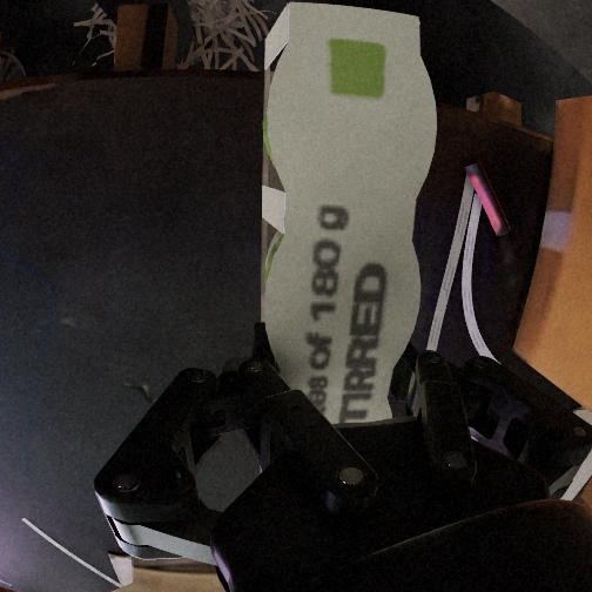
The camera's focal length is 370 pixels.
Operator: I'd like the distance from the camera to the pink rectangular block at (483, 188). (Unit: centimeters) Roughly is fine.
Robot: 34 cm
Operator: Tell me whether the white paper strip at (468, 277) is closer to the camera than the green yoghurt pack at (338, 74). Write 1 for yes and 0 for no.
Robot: 0
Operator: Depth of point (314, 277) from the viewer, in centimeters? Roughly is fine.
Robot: 12 cm
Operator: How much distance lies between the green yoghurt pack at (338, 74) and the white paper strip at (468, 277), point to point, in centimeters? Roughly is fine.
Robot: 34 cm
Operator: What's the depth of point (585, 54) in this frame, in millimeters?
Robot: 1056 mm
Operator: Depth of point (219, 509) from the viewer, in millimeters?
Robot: 439 mm
